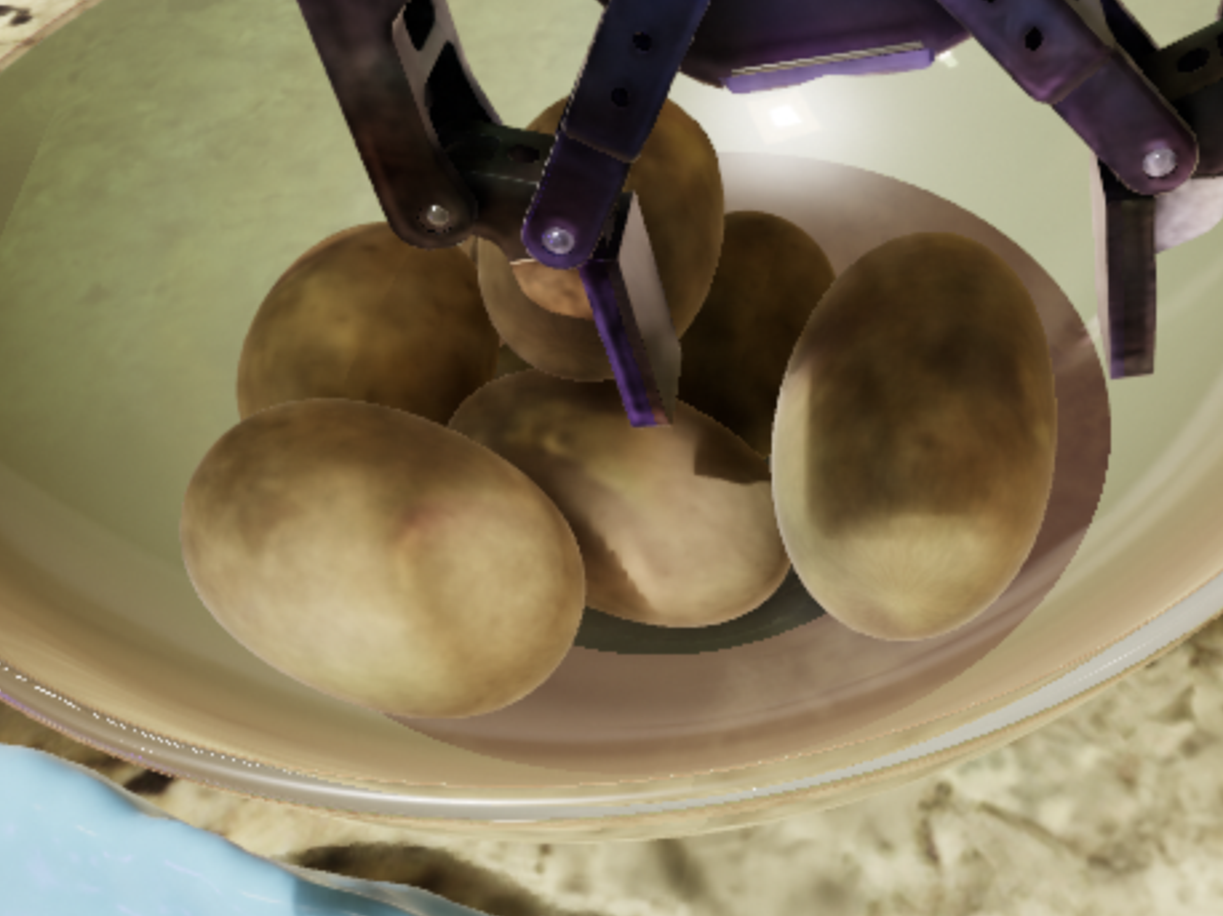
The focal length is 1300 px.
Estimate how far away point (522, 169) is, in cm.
20.7
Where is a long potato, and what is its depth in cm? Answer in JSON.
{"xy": [911, 468], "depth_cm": 22.1}
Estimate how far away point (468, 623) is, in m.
0.220
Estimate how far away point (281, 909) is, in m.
0.150
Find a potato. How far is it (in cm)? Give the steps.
Position in the image: (308, 516)
Edges: (197, 466), (568, 651)
Span in pixels = sqrt((568 - 197)^2 + (651 - 466)^2) = 415 px
Real span ≈ 7.0 cm
Depth = focal length * real span / span in pixels = 1300 * 7.0 / 415 = 21.9 cm
